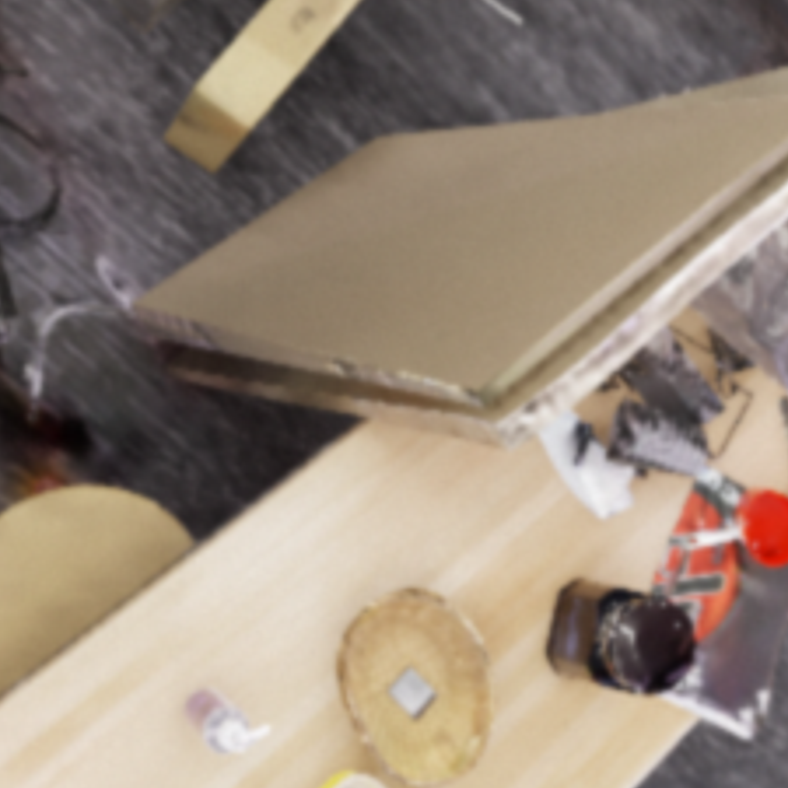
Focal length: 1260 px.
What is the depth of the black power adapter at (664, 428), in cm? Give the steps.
Physical size ≈ 17.1 cm
Opposite edges: (657, 472), (679, 347)
Size in pixels = sqrt((679 - 657)^2 + (472 - 347)^2) = 127 px
Depth = focal length * physical size / size in pixels = 1260 * 17.1 / 127 = 169.7 cm
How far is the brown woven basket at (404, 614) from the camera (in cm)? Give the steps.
Physical size ≈ 23.0 cm
Opposite edges: (384, 595), (458, 779)
Size in pixels = sqrt((458 - 384)^2 + (779 - 595)^2) = 198 px
Depth = focal length * physical size / size in pixels = 1260 * 23.0 / 198 = 146.4 cm
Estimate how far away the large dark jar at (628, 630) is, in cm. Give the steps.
Physical size ≈ 11.6 cm
Opposite edges: (615, 689), (638, 591)
Size in pixels = sqrt((638 - 615)^2 + (689 - 591)^2) = 101 px
Depth = focal length * physical size / size in pixels = 1260 * 11.6 / 101 = 144.7 cm
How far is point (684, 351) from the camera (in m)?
1.697
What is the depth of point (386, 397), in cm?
146.8
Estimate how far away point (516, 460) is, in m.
1.628
